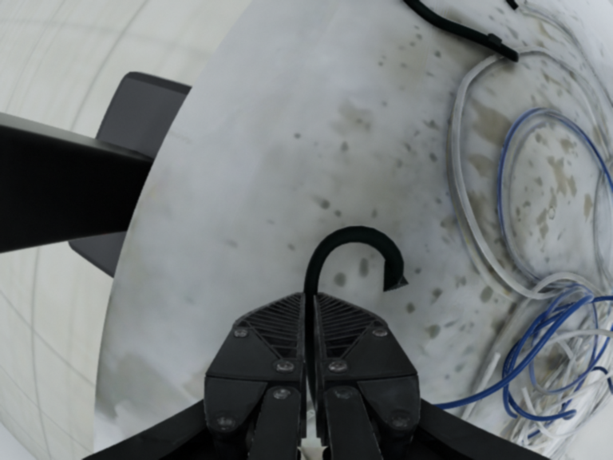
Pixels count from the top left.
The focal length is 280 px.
[INFO] distance between the black tie seen at <448, 25> and the blue cable seen at <571, 307>: 20.8 cm
[INFO] farther-by the black tie seen at <448, 25> vs the blue cable seen at <571, 307>: 4.1 cm
[INFO] nearer the camera, point <307, 327> or point <186, 59>: Point <307, 327>
